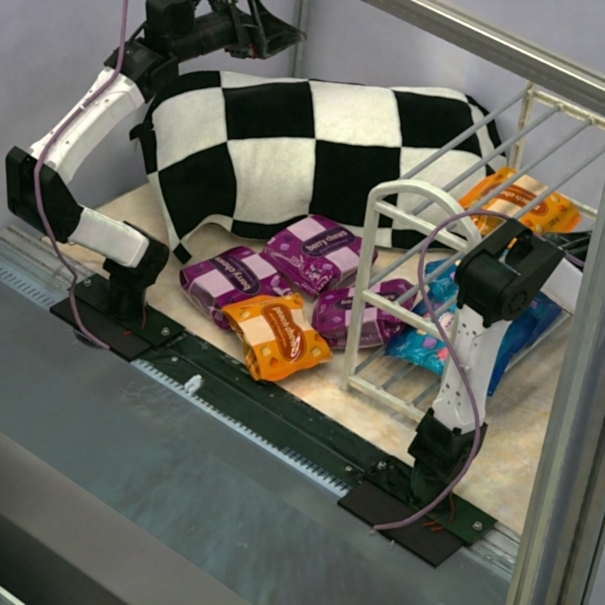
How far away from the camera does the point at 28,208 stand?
2.769 meters

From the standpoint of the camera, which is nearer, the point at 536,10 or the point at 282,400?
the point at 282,400

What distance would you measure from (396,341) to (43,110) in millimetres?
711

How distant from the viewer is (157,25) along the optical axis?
2779mm

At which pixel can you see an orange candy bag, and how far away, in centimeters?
(289,338), 297.9 centimeters

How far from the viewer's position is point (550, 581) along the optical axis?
2360 millimetres

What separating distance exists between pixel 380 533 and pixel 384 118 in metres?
0.869

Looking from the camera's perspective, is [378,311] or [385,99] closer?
[378,311]

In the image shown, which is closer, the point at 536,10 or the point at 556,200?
the point at 556,200

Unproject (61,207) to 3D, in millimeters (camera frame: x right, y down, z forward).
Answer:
(-346, -136, 2749)

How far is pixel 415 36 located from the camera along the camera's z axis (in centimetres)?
348.7

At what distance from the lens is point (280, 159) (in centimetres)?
323.4

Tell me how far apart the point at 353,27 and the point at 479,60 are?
11.28 inches

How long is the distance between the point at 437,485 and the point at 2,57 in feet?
3.228

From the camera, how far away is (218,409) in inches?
114.49

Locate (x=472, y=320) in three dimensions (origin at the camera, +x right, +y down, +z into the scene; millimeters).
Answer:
(231, 24, 2601)

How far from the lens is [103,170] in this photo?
11.138 feet

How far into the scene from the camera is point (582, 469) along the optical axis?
2193 millimetres
